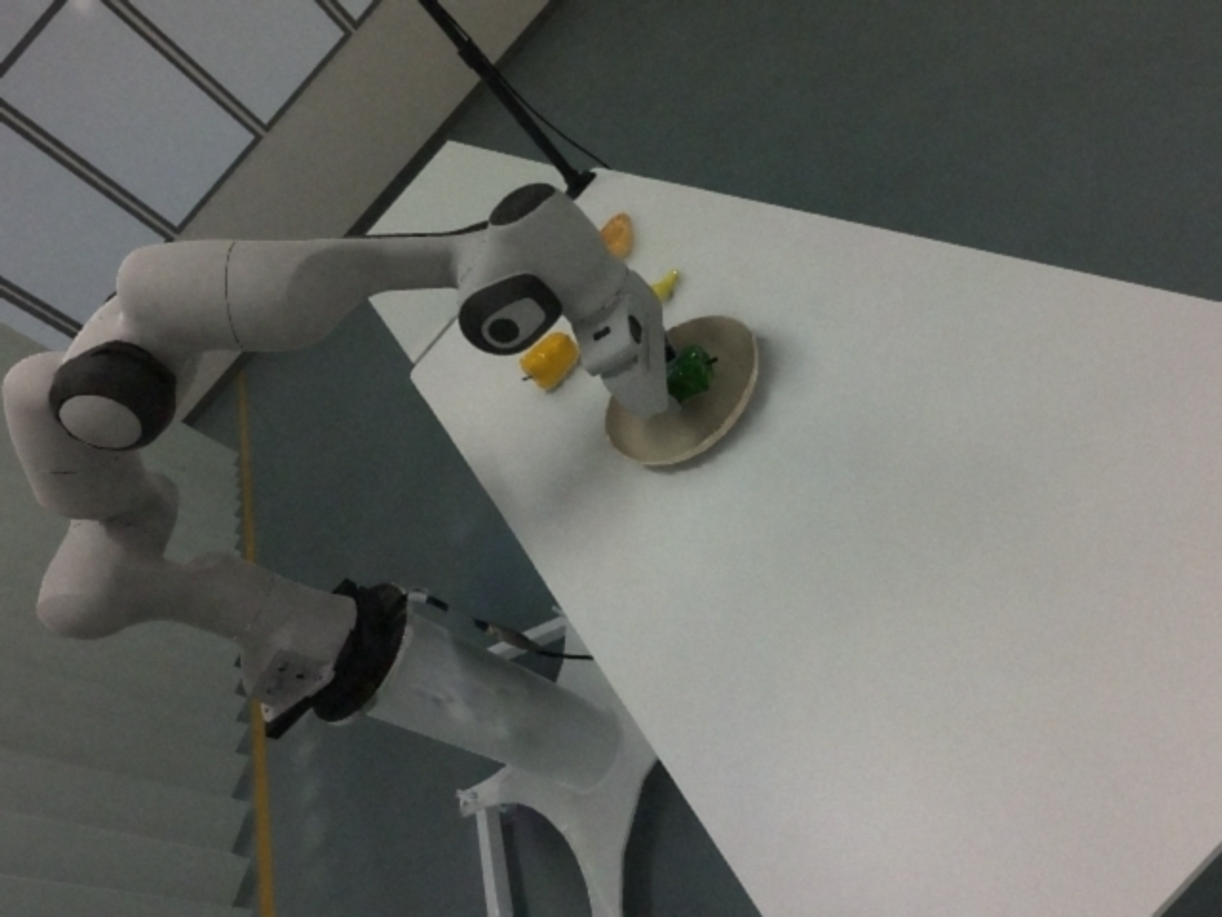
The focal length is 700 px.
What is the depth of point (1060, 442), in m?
0.579
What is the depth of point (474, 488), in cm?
263.7
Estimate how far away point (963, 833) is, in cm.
47.9
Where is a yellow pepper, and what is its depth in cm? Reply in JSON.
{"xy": [548, 356], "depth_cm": 107.8}
